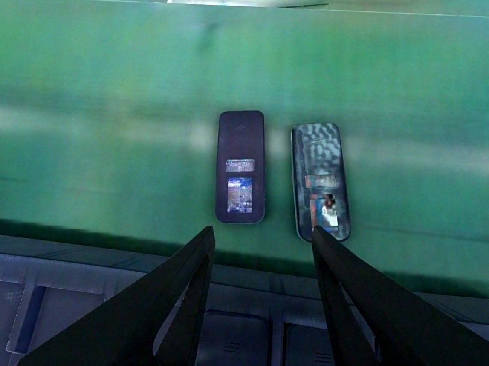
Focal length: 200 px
fingertip plane to point 462,196 = 85 mm.
end effector to point 173,73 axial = 195 mm.
distance camera to the dark phone seen at 309,170 = 193 mm.
fingertip-to-point 35,156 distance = 285 mm.
the dark phone seen at 309,170 offset left or right of the gripper = Right by 45 mm.
point 462,196 sideways distance from gripper = Right by 193 mm.
